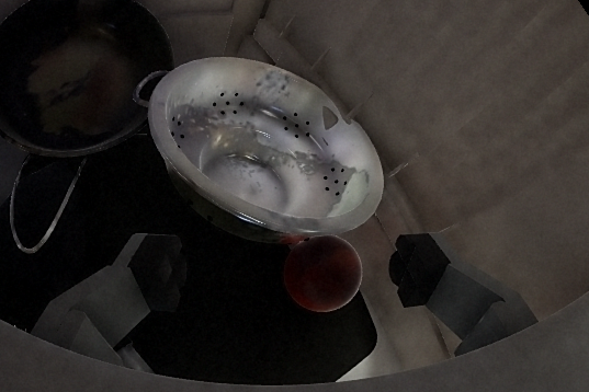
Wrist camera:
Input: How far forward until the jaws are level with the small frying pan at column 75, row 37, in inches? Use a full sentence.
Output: Along the gripper's pointing direction, the small frying pan at column 75, row 37 lies ahead of the fingertips by 2.0 in.
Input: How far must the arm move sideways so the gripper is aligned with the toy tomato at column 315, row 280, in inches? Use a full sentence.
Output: I need to move sideways to line up with the toy tomato at column 315, row 280, and the move is 0.5 in right.
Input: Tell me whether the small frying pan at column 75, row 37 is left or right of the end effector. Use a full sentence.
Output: In this image, the small frying pan at column 75, row 37 sits on the gripper's left.
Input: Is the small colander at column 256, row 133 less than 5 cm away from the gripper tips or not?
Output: No.
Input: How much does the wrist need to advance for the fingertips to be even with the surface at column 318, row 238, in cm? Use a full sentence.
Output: Projected onto the approach axis, the distance from the fingertips to the surface at column 318, row 238 comes to 3.0 cm.
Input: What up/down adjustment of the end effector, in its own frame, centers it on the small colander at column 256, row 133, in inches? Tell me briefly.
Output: Move the gripper 0.7 in up.
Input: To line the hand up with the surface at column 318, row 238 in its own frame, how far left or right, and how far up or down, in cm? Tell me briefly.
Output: It's 1.5 cm right and 1.8 cm down.
